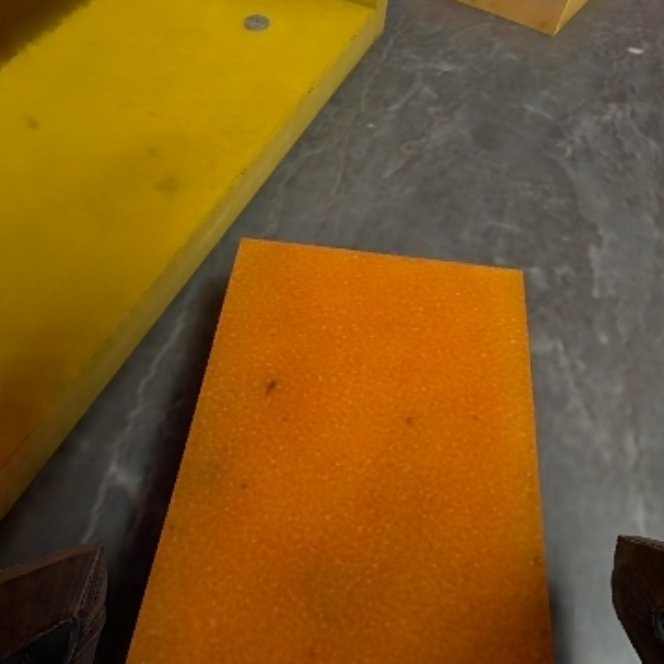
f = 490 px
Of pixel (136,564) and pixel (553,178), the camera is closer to pixel (136,564).
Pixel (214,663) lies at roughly 72 millimeters from the camera.
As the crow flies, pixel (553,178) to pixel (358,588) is 152 millimeters.
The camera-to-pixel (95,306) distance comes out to 122 millimeters.
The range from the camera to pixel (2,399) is 106 millimeters.
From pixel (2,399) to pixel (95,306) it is 30 millimeters.
